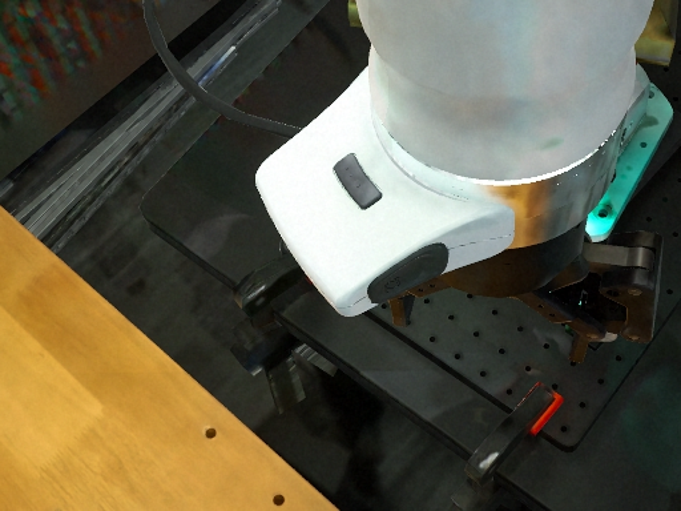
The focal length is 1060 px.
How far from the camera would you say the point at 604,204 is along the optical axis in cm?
86.8

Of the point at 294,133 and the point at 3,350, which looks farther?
the point at 3,350

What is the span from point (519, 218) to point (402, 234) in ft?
0.132

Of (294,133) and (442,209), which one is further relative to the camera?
(294,133)

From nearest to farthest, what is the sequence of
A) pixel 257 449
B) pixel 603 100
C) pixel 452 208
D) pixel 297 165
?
1. pixel 603 100
2. pixel 452 208
3. pixel 297 165
4. pixel 257 449

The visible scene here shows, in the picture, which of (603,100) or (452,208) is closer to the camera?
(603,100)

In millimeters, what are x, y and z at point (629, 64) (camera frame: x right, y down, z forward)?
(91, -60, 335)

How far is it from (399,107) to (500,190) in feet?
0.139

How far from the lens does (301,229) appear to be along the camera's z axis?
36.6 cm

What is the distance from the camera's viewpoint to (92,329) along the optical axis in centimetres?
91.5

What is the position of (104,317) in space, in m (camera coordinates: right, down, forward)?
(-0.205, 0.054, 0.920)

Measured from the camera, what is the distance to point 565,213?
36.4cm

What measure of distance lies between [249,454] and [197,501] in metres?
0.054

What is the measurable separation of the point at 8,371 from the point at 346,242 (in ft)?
2.038

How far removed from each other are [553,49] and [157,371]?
26.00 inches

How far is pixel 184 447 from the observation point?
0.850 meters

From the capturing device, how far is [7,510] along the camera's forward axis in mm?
836

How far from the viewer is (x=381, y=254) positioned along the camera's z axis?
0.353 meters

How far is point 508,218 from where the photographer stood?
13.84 inches

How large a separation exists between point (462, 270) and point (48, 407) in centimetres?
56.1

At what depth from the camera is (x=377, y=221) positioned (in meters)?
0.357

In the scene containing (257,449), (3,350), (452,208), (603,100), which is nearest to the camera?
(603,100)

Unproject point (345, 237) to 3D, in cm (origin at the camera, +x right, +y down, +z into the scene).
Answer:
(0.2, -0.6, 35.9)
